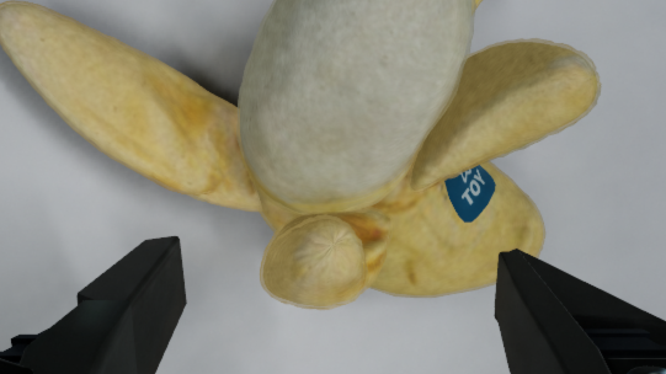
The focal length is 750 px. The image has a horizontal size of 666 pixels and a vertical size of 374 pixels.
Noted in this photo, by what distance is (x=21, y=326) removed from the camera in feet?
0.577

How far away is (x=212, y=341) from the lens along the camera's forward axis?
19.9 cm

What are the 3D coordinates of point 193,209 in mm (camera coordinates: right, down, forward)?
(-35, 6, 186)

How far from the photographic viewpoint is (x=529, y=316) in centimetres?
9.5

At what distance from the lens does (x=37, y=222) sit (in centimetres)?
17.1

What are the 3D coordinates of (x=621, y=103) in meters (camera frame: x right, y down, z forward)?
(0.090, -0.026, 0.237)

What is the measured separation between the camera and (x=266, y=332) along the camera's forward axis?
20.5 centimetres

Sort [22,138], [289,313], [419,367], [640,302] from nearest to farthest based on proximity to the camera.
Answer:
1. [22,138]
2. [289,313]
3. [419,367]
4. [640,302]

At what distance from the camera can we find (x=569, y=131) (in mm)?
231

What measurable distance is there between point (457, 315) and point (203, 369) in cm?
8.1

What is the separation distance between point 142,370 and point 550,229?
170 millimetres

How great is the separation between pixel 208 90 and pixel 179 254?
0.070 metres

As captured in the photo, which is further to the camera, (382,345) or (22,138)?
(382,345)

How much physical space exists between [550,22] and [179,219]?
119mm

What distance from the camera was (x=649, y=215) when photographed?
0.257 meters

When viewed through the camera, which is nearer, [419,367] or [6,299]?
[6,299]

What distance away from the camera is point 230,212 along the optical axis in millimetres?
190
